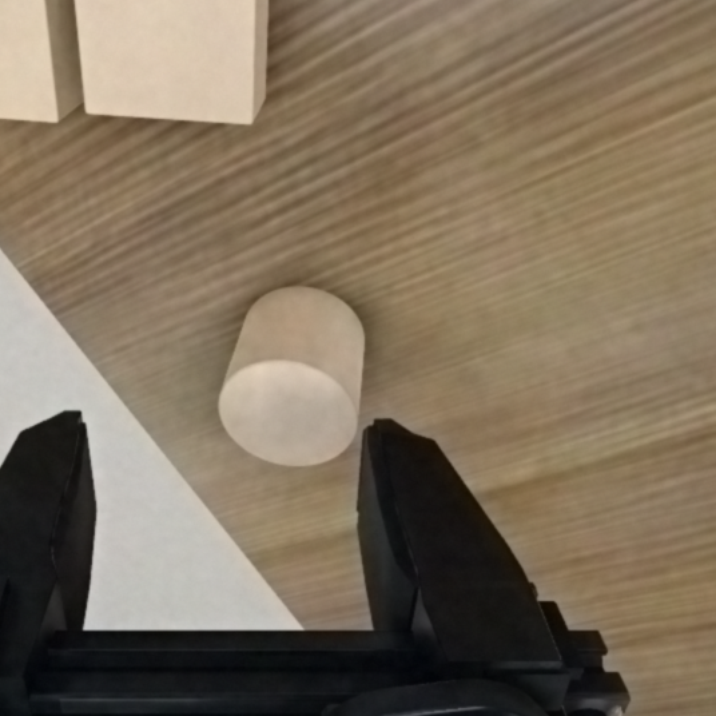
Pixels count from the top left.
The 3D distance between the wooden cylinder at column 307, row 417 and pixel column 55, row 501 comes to 6.0 cm.
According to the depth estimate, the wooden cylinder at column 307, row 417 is 15.3 cm from the camera.
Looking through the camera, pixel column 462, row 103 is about 14.6 cm away.
